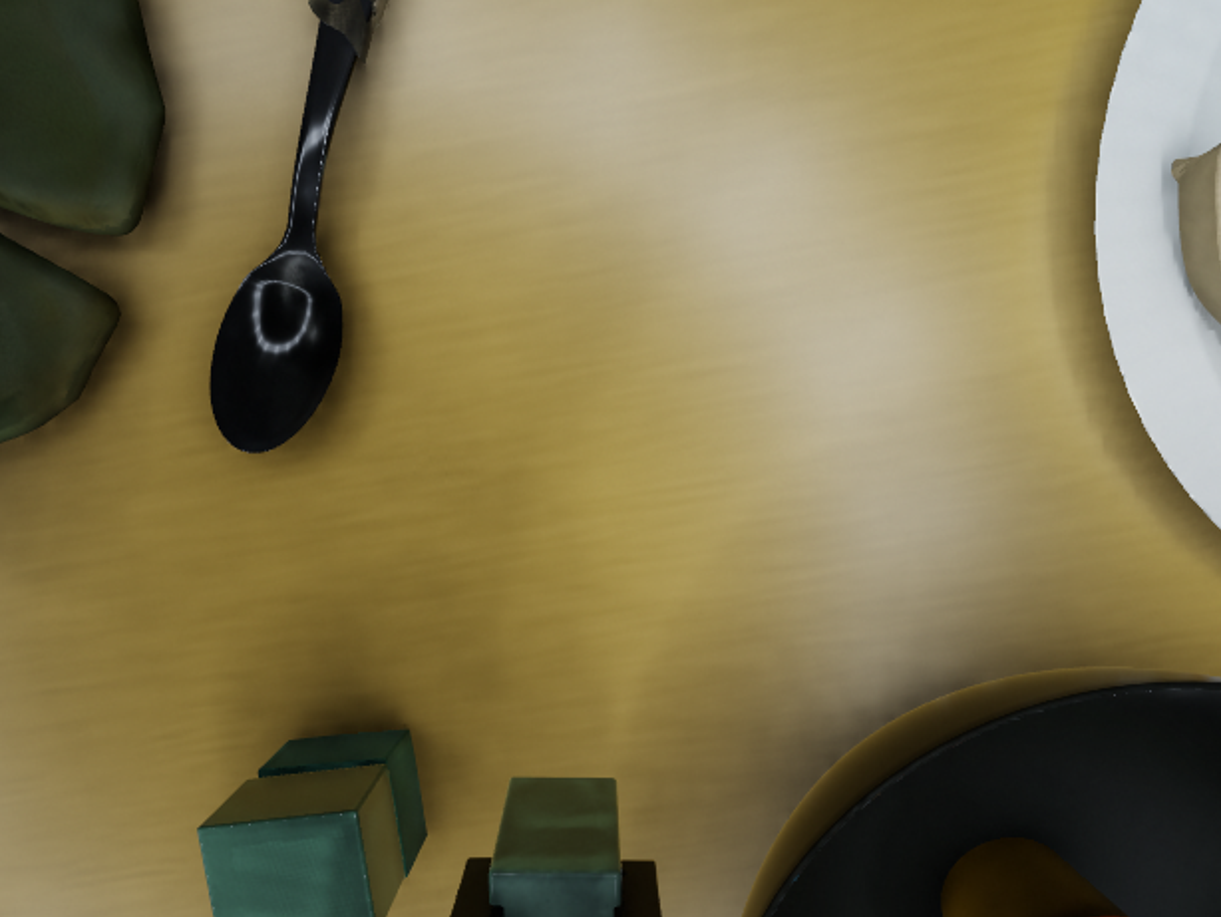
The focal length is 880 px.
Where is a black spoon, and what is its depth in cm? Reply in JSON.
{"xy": [301, 305], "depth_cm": 22.9}
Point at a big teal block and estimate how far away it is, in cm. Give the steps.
Pixel: (261, 890)
Opposite edges: (204, 870), (401, 848)
Size in pixels = sqrt((401 - 204)^2 + (870 - 848)^2) = 198 px
Actual size: about 4.5 cm
Distance = focal length * actual size / size in pixels = 880 * 4.5 / 198 = 20.0 cm
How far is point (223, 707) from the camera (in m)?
0.25
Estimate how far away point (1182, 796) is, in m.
0.23
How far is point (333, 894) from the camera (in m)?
0.20
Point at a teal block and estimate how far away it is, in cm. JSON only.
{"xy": [559, 880], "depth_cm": 12.5}
